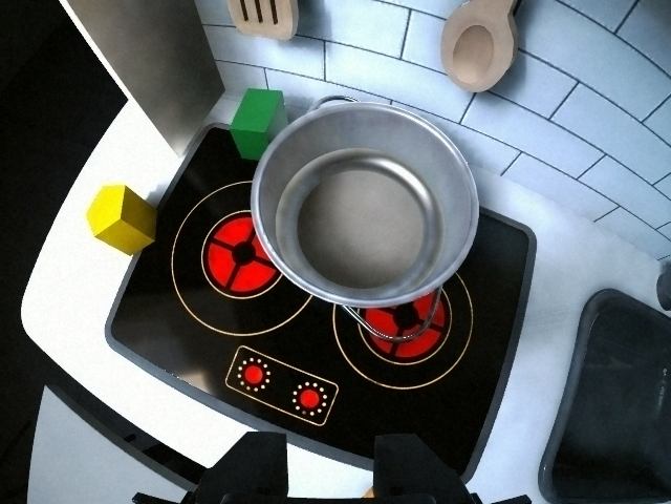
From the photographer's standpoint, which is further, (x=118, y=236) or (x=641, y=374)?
(x=641, y=374)

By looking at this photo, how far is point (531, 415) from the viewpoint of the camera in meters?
0.181

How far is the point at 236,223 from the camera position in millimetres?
217

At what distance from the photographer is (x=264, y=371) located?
0.190 meters

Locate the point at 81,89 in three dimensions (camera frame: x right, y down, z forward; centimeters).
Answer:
(-110.4, -70.3, 100.7)

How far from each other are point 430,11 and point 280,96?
115 millimetres

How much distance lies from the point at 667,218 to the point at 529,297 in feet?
0.471

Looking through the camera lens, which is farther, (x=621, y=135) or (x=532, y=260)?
(x=532, y=260)

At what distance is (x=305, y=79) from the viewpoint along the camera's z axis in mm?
217

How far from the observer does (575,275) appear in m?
0.209

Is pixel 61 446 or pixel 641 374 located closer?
pixel 641 374

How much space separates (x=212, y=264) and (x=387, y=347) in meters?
0.125

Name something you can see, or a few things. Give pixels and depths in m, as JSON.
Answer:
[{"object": "yellow block", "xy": [116, 227], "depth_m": 0.179}, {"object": "wooden spoon", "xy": [463, 54], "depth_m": 0.134}, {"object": "metal pot", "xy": [401, 208], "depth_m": 0.219}]

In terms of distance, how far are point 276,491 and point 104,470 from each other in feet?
1.270

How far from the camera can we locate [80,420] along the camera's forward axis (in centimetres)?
28.3

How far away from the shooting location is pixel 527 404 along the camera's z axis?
0.183 meters

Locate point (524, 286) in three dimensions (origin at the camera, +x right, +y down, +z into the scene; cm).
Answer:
(13.3, 2.4, 20.4)

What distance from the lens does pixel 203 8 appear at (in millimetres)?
172
